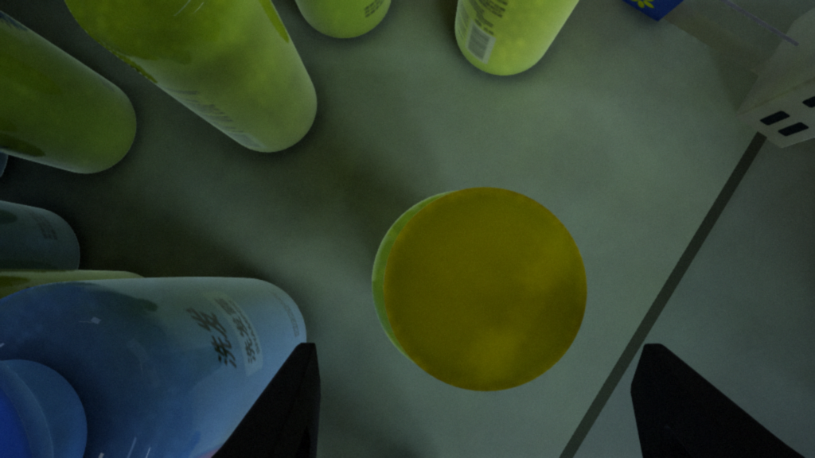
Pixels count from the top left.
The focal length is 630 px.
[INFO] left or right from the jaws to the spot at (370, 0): left
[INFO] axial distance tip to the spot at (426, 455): 96 mm
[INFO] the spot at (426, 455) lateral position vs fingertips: 5 mm left
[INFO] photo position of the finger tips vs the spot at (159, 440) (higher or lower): higher
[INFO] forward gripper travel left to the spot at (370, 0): 207 mm
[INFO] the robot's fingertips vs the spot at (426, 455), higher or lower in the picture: higher
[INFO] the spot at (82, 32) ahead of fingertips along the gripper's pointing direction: 236 mm
